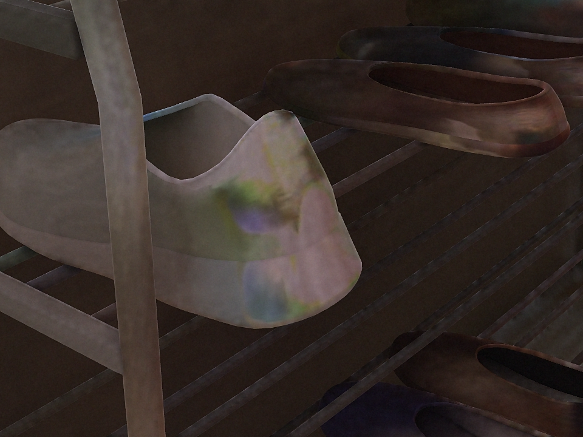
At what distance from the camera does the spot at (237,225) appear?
Roughly 554 mm.
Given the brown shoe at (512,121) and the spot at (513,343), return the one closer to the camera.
The brown shoe at (512,121).
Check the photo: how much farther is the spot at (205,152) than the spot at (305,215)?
Roughly 107 mm.
